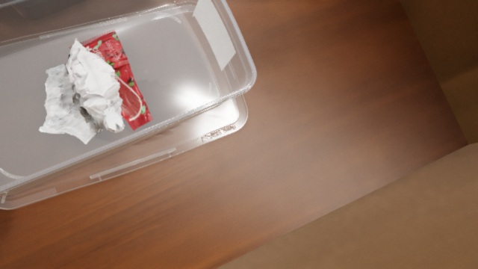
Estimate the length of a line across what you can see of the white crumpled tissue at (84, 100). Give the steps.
Physical size: about 10.1 cm
Edge pixels: (80, 139), (90, 52)
Apparent size = sqrt((90 - 80)^2 + (139 - 52)^2) = 88 px
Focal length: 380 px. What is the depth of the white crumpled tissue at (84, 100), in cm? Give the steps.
Distance = focal length * physical size / apparent size = 380 * 10.1 / 88 = 43.6 cm
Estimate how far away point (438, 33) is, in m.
0.576
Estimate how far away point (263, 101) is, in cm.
52.5
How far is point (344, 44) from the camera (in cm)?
57.8
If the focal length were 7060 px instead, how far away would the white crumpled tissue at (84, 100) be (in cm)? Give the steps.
Distance = focal length * physical size / apparent size = 7060 * 10.1 / 88 = 810.3 cm
